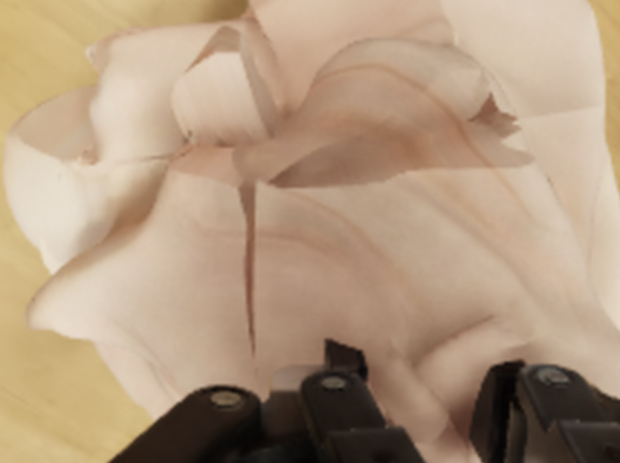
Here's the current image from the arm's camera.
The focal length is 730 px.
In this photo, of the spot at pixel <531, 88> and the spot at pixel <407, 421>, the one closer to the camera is the spot at pixel <407, 421>.
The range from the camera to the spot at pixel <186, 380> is 16.1 cm.
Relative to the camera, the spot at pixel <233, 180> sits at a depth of 16.0 cm.
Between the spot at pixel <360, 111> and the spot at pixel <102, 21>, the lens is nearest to the spot at pixel <360, 111>.
